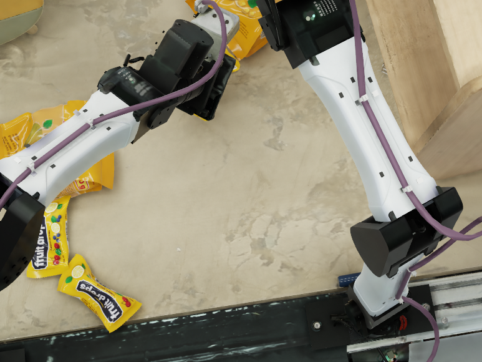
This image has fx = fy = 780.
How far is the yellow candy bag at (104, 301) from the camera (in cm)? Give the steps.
Actual span ≈ 11.8 cm
Edge pixels: (66, 270), (127, 319)
Span in the image = √((127 − 66)² + (319 − 270)²) = 78 px
Depth = focal length × actual span ÷ span in the image = 780 × 11.8 ÷ 78 = 118.0 cm
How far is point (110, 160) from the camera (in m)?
1.185
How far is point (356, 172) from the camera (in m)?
1.261
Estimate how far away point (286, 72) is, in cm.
128.8
